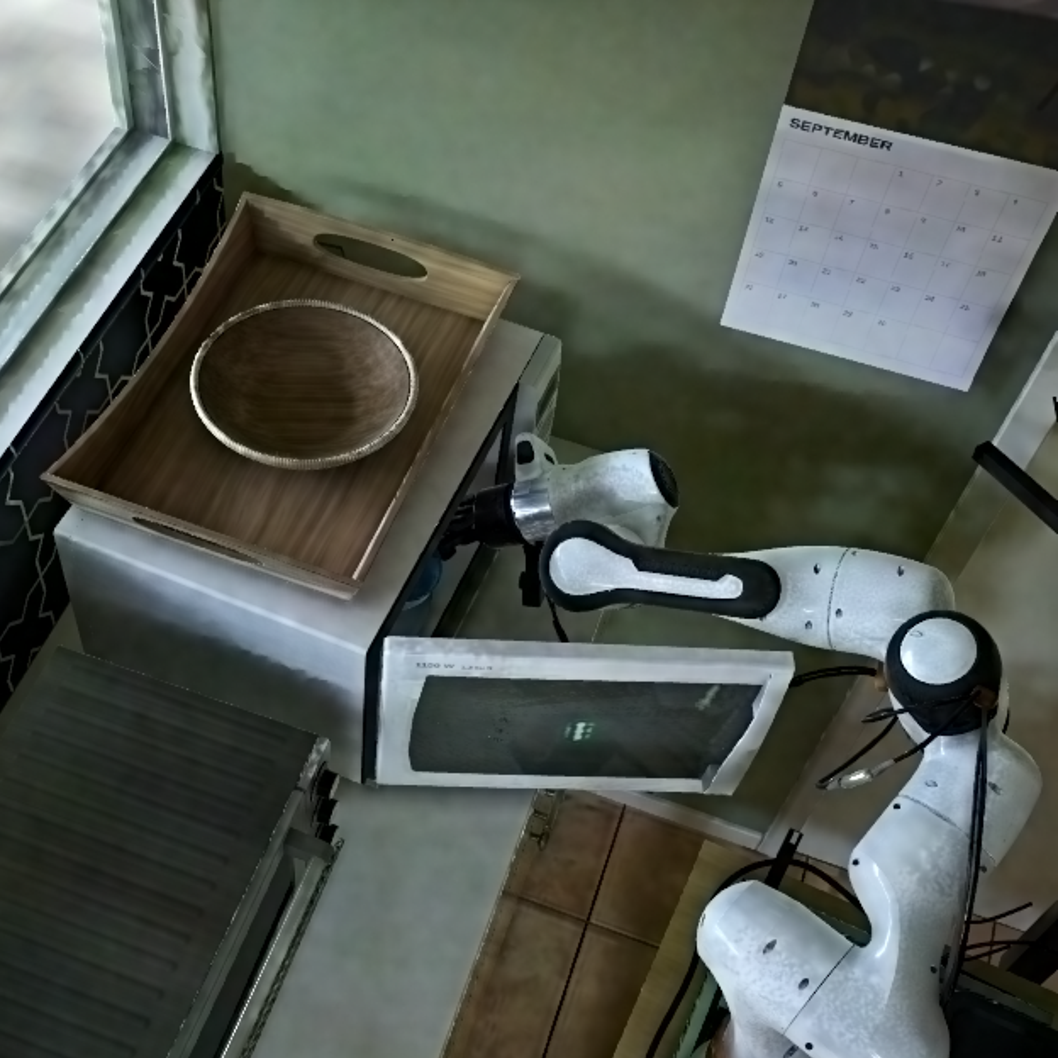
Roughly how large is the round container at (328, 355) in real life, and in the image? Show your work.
Real size ≈ 25.2 cm
Opposite edges: (189, 384), (418, 384)
Apparent size = 418 - 189 = 229 px
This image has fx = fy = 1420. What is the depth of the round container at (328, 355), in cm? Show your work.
Distance from the camera = focal length · real size / apparent size = 1420 · 25.2 / 229 = 156.3 cm
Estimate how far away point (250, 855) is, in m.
1.373
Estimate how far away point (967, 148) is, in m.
1.457
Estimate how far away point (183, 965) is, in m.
1.309
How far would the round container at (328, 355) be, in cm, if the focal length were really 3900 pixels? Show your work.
Distance from the camera = focal length · real size / apparent size = 3900 · 25.2 / 229 = 429.2 cm
